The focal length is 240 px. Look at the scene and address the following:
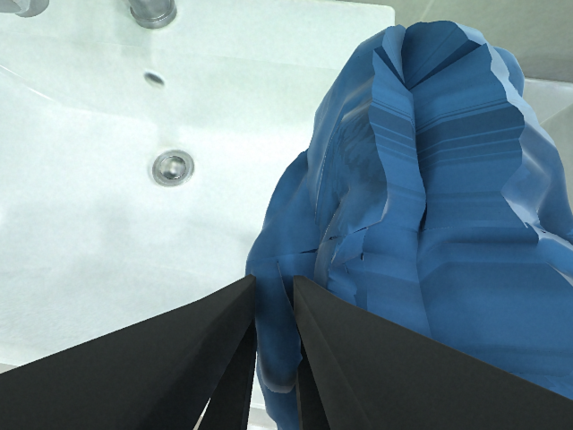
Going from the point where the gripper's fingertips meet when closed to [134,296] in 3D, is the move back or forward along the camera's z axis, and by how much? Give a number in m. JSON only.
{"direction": "forward", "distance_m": 0.194}

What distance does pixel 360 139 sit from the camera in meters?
0.065

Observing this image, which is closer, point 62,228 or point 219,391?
point 219,391

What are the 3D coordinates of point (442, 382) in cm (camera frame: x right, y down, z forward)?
(1.2, 1.3, 1.9)

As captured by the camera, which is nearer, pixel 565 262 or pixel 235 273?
pixel 565 262

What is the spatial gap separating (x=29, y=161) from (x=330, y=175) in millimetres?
433

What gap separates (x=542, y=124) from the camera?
13.40 inches

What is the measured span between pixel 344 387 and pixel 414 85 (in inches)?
3.96

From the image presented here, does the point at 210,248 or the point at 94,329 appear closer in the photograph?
the point at 94,329

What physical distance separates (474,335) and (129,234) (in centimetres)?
37.2

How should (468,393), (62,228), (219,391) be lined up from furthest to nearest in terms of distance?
1. (62,228)
2. (219,391)
3. (468,393)

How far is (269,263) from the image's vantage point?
0.236 ft

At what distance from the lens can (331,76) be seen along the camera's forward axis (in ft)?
0.858

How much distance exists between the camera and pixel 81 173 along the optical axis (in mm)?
332

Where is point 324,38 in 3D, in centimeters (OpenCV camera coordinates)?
(4.1, -19.4, 26.3)

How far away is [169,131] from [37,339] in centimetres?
28.3

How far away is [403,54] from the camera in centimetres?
10.1

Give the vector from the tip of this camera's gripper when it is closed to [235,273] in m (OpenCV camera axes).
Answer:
(-0.062, 0.048, 0.220)

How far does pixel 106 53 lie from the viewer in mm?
270

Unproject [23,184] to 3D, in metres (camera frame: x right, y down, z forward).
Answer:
(-0.344, -0.039, 0.307)

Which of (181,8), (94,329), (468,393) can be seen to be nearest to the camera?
(468,393)

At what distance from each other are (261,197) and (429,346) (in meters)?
0.300

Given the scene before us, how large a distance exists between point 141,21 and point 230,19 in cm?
9.5

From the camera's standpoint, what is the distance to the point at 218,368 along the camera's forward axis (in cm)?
3.4

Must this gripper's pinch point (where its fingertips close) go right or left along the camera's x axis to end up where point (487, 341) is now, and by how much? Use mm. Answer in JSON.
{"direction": "right", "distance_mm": 46}

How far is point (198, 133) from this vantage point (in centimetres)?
35.6

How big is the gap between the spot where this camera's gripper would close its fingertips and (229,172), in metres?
0.286
